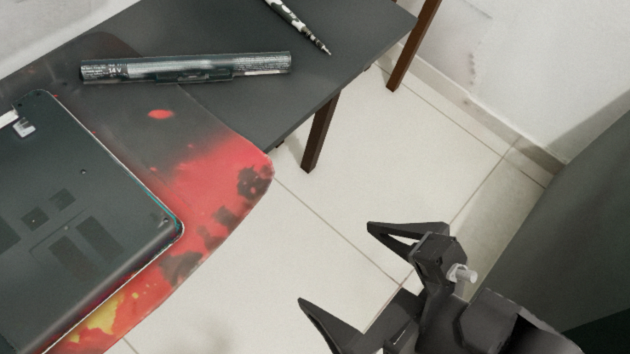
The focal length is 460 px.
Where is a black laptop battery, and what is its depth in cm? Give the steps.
Position in the image: (155, 70)
Edges: (81, 73), (291, 65)
Apparent span = sqrt((291 - 81)**2 + (73 - 65)**2) = 210 px
Actual span ~ 27.3 cm
Depth = focal length * actual span / apparent span = 460 * 27.3 / 210 = 59.8 cm
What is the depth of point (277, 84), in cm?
63.8
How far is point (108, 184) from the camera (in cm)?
51.1
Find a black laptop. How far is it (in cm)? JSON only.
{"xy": [36, 262], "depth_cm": 46.4}
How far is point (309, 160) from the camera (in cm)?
139.6
